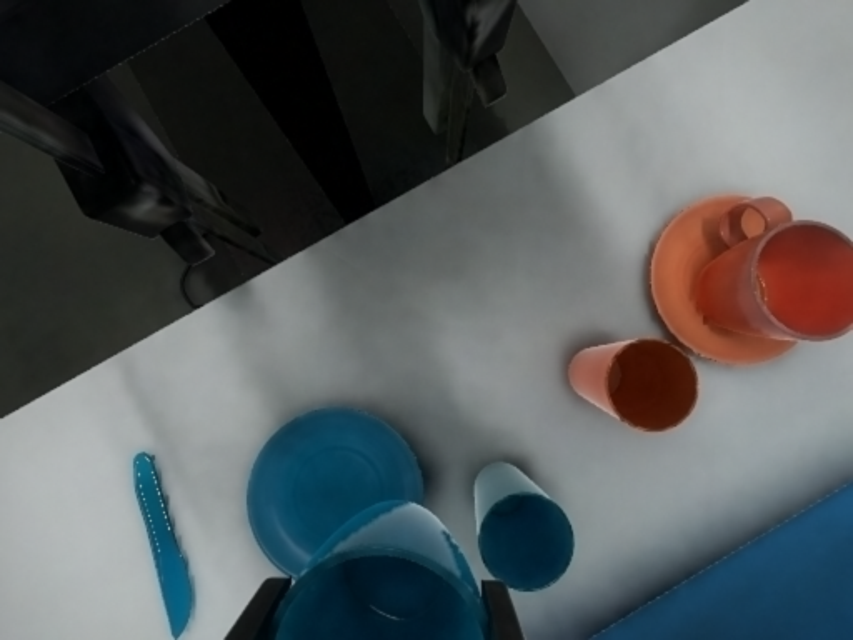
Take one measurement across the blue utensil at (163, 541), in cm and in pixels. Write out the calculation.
True size ~ 10.1 cm
Edges: (141, 453), (185, 626)
Apparent size = sqrt((185 - 141)**2 + (626 - 453)**2) = 179 px
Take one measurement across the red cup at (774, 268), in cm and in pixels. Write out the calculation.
True size ~ 6.9 cm
Edges: (774, 198), (774, 338)
Apparent size = 338 - 198 = 140 px
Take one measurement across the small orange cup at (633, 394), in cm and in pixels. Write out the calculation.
True size ~ 4.3 cm
Edges: (633, 340), (633, 428)
Apparent size = 428 - 340 = 88 px
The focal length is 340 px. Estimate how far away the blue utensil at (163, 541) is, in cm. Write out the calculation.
Depth = focal length * true size / apparent size = 340 * 10.1 / 179 = 19.2 cm
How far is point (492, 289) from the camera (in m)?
0.207
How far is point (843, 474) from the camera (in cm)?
19.9
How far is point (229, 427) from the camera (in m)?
0.203
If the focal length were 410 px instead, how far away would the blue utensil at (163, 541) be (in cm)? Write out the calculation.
Depth = focal length * true size / apparent size = 410 * 10.1 / 179 = 23.1 cm
